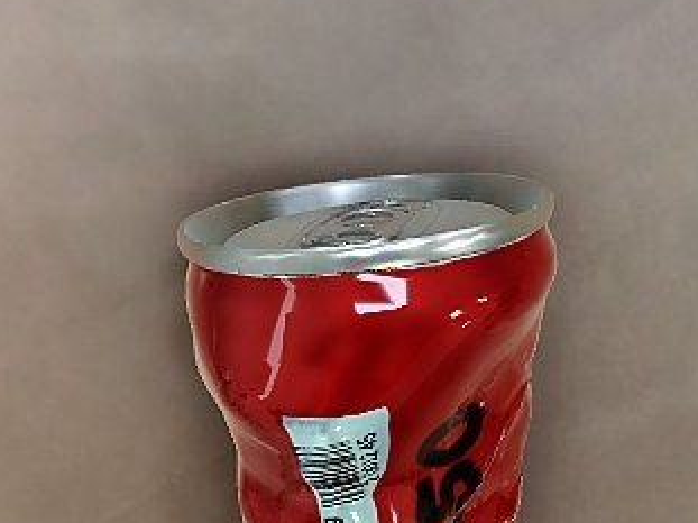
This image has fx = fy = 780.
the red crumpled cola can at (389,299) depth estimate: 0.086 m
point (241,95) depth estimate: 0.137 m
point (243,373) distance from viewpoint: 0.092 m
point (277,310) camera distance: 0.089 m
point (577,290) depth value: 0.140 m
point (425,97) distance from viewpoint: 0.135 m
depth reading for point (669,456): 0.144 m
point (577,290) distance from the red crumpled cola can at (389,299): 0.065 m
